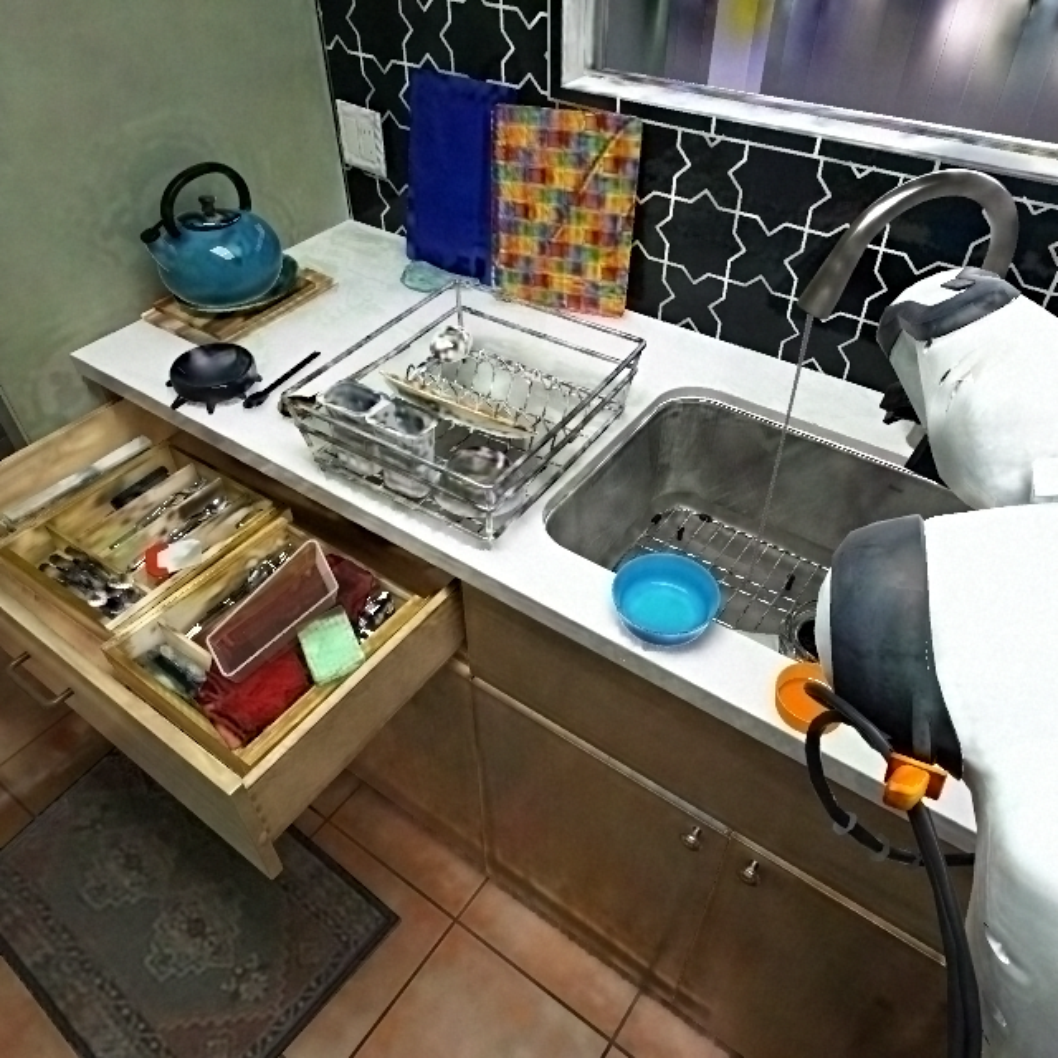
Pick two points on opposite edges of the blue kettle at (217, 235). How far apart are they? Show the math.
Actual size ≈ 18.2 cm
Opposite edges: (158, 270), (254, 214)
Size in pixels = √((254 − 158)² + (270 − 214)²) = 111 px
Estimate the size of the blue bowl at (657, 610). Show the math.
Actual size ≈ 11.5 cm
Opposite edges: (613, 600), (720, 600)
Size in pixels = 720 − 613 = 107 px
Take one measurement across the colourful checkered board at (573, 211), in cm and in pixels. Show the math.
Actual size ≈ 23.9 cm
Opposite edges: (491, 204), (632, 217)
Size in pixels = √((632 − 491)² + (217 − 204)²) = 142 px
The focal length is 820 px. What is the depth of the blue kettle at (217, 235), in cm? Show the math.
Distance = focal length × actual size ÷ size in pixels = 820 × 18.2 ÷ 111 = 134.5 cm
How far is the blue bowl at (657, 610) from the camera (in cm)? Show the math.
Distance = focal length × actual size ÷ size in pixels = 820 × 11.5 ÷ 107 = 88.1 cm
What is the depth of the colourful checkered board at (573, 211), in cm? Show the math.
Distance = focal length × actual size ÷ size in pixels = 820 × 23.9 ÷ 142 = 138.0 cm
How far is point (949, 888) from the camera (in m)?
0.31
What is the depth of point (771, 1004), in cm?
120.0
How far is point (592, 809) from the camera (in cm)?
118.4
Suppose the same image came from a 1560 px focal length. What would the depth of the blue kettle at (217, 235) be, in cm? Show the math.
Distance = focal length × actual size ÷ size in pixels = 1560 × 18.2 ÷ 111 = 255.8 cm
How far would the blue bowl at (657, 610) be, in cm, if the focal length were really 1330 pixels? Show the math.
Distance = focal length × actual size ÷ size in pixels = 1330 × 11.5 ÷ 107 = 142.9 cm
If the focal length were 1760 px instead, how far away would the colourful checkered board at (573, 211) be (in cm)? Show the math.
Distance = focal length × actual size ÷ size in pixels = 1760 × 23.9 ÷ 142 = 296.2 cm
